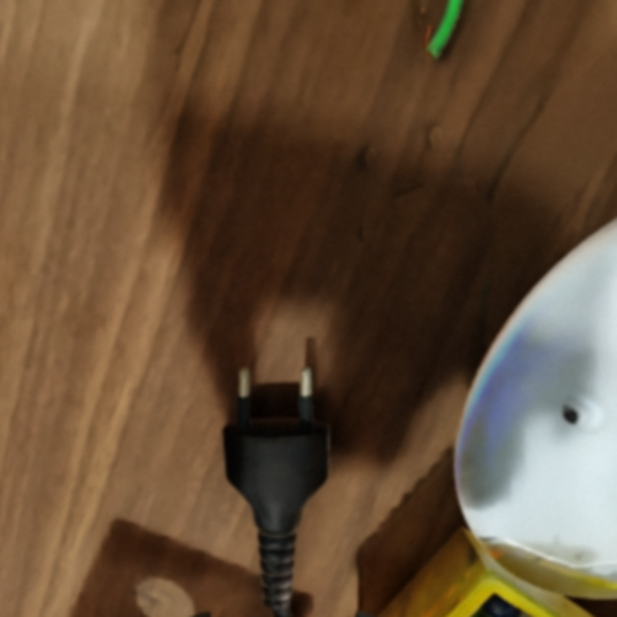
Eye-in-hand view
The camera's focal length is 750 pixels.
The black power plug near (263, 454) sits 0.220m from the camera.
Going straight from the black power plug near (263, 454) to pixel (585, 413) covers 0.091m.
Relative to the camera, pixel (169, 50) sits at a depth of 0.209m.
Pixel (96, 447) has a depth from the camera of 0.234m.
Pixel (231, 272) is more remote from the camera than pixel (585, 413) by 0.040m.
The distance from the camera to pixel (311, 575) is 0.247m.
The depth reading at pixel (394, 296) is 0.226m.
